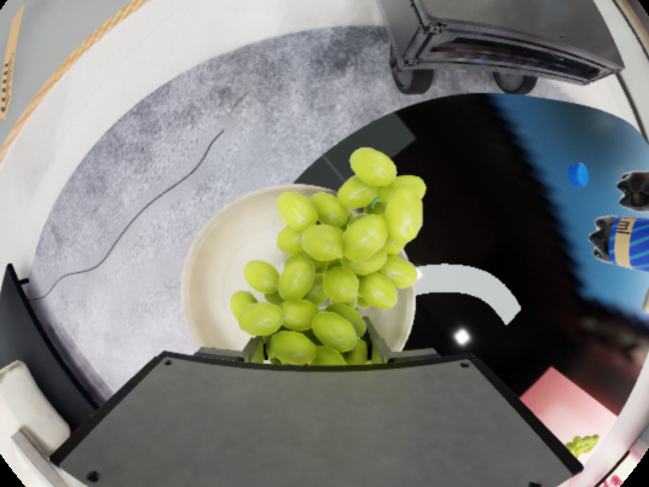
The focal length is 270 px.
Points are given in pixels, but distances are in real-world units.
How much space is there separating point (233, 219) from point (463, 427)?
208mm

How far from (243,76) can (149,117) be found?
286 millimetres

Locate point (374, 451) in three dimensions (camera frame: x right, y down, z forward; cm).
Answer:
(1.4, 6.0, 6.1)

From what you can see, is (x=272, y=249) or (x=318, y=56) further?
(x=318, y=56)

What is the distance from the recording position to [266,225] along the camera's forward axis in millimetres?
227

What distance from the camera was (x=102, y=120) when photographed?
56.7 centimetres

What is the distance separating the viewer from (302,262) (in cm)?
15.4

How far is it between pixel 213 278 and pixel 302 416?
0.600 ft

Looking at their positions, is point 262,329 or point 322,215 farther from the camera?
point 322,215

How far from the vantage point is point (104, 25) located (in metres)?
0.51

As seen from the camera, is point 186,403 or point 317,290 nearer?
point 186,403

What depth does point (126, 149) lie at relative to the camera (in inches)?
22.73

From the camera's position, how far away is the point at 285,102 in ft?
1.88

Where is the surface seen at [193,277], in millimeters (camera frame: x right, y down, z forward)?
(-112, 30, 213)

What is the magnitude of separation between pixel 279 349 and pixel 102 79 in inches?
39.32

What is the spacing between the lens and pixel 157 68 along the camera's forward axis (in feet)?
1.81

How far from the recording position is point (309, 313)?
15.9 centimetres
